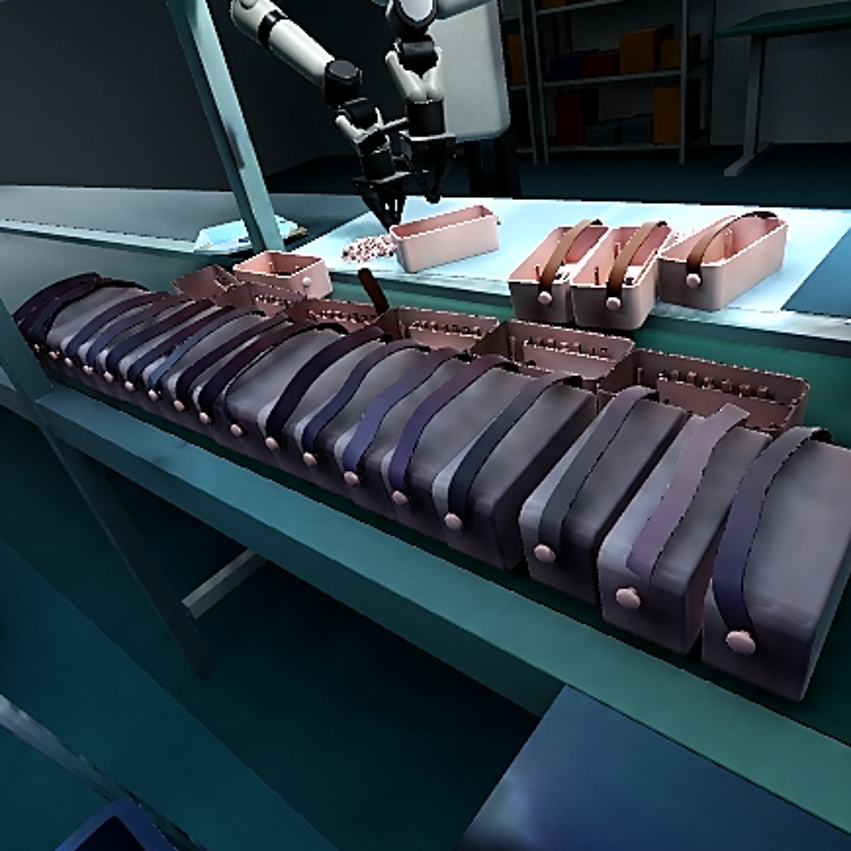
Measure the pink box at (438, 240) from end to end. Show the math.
True size ≈ 18.2 cm
Endpoints: (393, 252), (500, 224)
Size in pixels = √((500 − 393)² + (252 − 224)²) = 111 px
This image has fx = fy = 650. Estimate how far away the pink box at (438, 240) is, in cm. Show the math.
Distance from the camera = focal length × true size ÷ size in pixels = 650 × 18.2 ÷ 111 = 106.6 cm
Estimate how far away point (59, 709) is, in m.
1.385
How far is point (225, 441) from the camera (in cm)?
76.1
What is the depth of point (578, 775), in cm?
40.0
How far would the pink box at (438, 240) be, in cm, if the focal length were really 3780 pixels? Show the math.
Distance from the camera = focal length × true size ÷ size in pixels = 3780 × 18.2 ÷ 111 = 619.8 cm
